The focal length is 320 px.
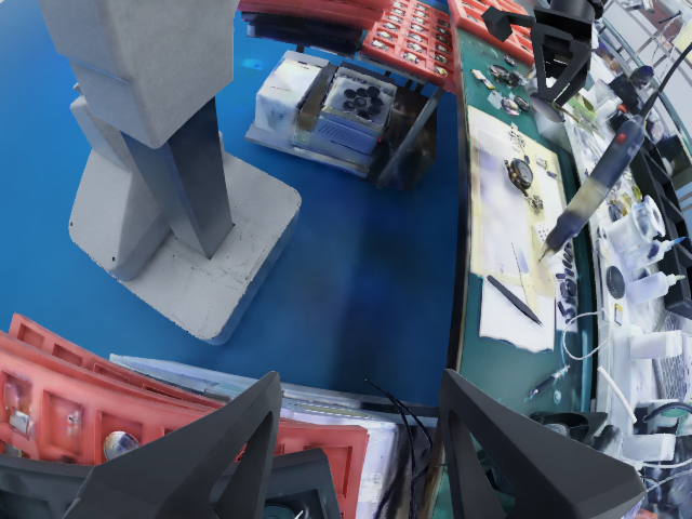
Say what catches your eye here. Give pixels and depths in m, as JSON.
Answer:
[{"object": "red tray", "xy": [397, 51], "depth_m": 0.695}, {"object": "electric screwdriver", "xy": [622, 140], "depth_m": 0.267}, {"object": "work mat", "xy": [491, 200], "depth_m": 0.421}, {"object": "box", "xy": [334, 93], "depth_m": 1.017}]

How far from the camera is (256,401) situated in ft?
0.271

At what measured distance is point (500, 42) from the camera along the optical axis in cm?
62.5

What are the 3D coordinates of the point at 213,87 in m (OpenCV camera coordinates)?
(-0.178, -0.231, 0.357)

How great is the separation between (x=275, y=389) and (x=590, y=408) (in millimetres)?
510

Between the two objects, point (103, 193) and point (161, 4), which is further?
point (103, 193)

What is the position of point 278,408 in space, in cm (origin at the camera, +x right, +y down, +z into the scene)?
(-2.5, 5.4, 10.5)

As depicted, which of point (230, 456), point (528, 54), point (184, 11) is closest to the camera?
point (230, 456)

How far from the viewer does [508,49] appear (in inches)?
24.97

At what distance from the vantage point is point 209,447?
0.055 metres

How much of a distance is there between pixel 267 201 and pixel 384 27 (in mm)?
612

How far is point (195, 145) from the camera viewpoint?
0.432 m

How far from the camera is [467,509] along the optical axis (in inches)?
2.71

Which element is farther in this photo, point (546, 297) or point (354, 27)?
point (354, 27)

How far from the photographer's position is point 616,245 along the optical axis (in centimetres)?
36.5

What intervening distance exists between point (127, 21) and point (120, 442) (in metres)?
0.384

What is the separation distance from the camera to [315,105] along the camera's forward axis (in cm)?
101.6

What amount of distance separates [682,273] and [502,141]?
56.0cm
